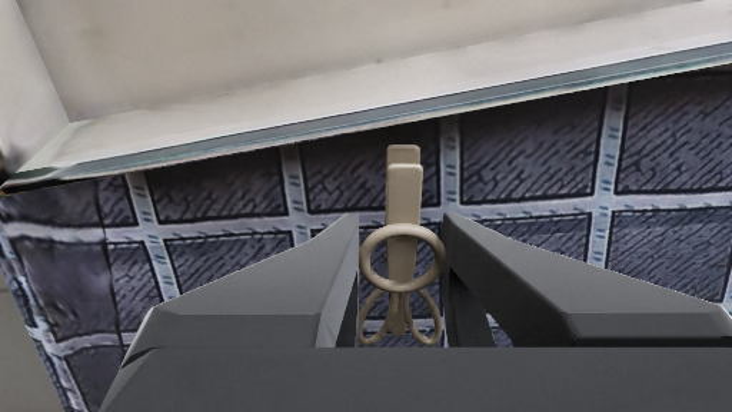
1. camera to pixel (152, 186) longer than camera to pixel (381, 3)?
yes
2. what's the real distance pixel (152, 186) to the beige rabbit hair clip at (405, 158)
around 8.1 centimeters
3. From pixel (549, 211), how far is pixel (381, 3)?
around 7.7 centimeters
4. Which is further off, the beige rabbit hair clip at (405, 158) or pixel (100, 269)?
pixel (100, 269)
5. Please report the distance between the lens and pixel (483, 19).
around 14.5 centimeters
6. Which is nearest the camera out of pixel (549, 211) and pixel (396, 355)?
pixel (396, 355)
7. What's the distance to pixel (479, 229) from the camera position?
around 11.4 centimeters
